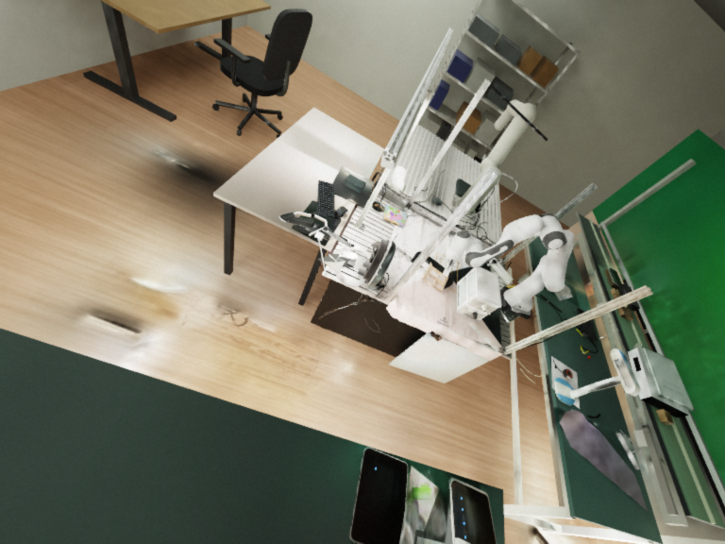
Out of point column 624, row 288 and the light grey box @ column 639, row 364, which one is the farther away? point column 624, row 288
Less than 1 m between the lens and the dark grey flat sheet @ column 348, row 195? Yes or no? no
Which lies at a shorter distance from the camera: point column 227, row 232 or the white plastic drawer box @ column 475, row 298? the white plastic drawer box @ column 475, row 298
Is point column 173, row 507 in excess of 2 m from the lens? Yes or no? no
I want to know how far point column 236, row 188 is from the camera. 1.60 m
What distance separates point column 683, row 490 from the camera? 1.07 m
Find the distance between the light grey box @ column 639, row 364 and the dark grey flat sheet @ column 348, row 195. 1.99 m
